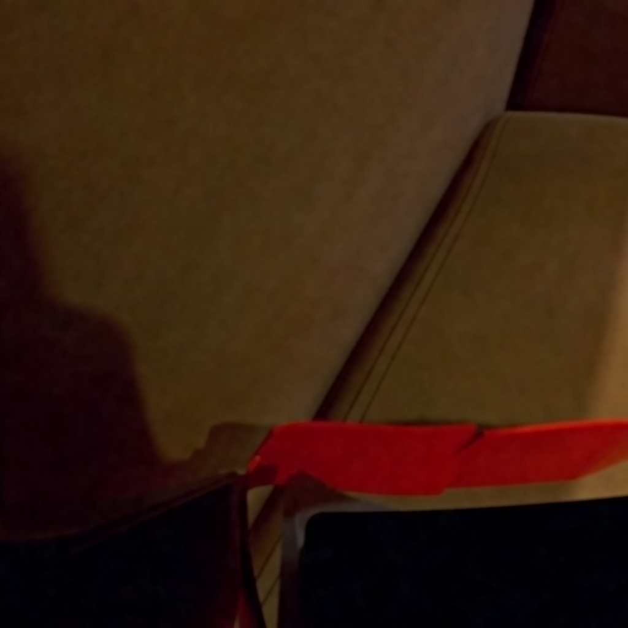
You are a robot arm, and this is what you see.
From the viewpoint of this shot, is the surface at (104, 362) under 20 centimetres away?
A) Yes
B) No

A)

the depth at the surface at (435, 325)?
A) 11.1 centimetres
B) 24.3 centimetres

B)

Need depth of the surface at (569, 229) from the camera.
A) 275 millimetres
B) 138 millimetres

A)

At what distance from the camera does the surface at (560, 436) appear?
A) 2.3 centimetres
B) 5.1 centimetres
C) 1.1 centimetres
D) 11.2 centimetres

D)

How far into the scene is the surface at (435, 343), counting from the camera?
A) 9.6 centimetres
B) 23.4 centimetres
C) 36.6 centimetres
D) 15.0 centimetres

B)

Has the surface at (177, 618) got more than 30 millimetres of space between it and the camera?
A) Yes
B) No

A)

